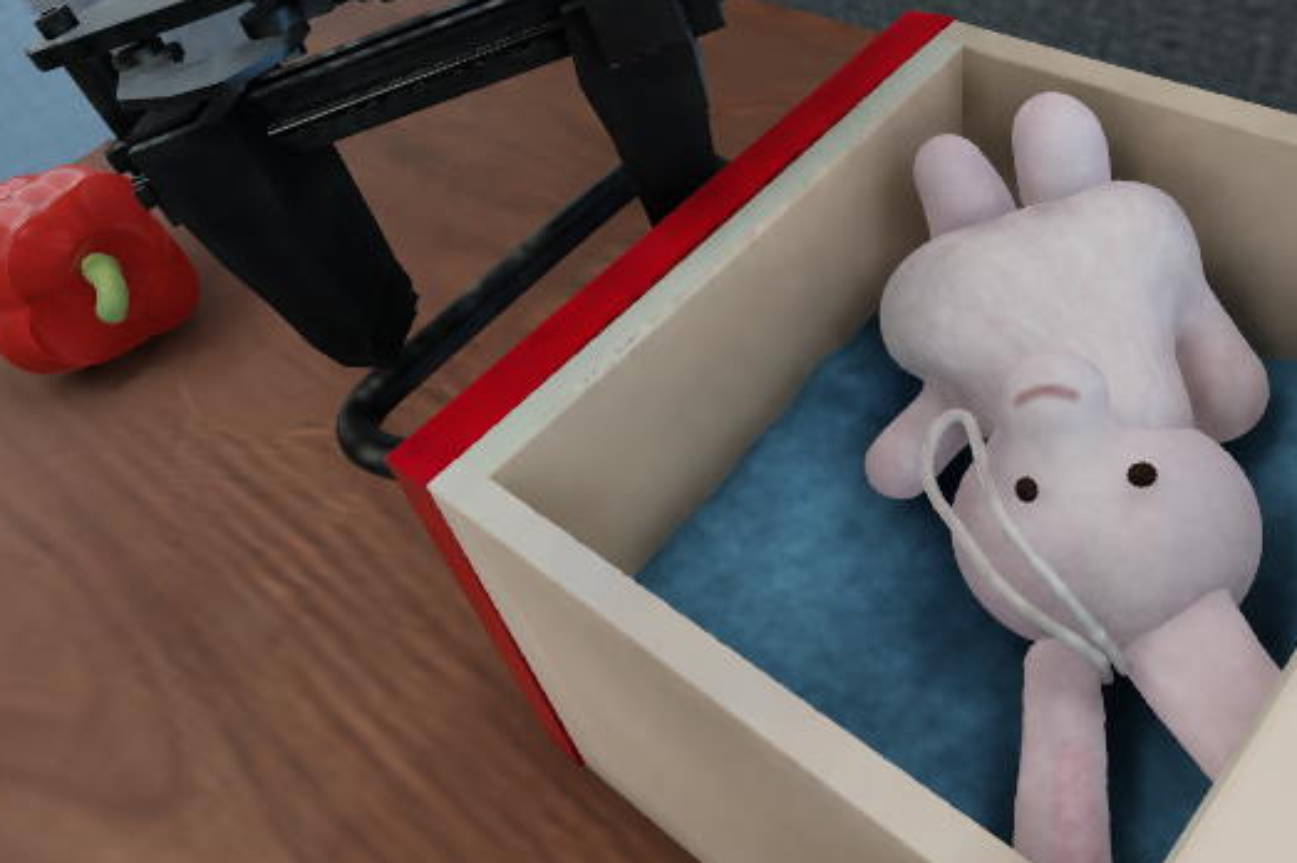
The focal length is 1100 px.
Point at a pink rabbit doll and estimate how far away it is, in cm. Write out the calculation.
Position in the image: (1080, 437)
Endpoints: (951, 134), (1205, 775)
Size in pixels = √((1205 − 951)² + (775 − 134)²) = 689 px
Actual size ≈ 9.2 cm
Distance from the camera = focal length × actual size / size in pixels = 1100 × 9.2 / 689 = 14.7 cm
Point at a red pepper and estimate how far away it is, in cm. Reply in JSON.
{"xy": [55, 298], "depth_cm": 27.5}
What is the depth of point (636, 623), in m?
0.119
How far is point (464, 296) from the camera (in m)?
0.221
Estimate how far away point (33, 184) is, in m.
0.277
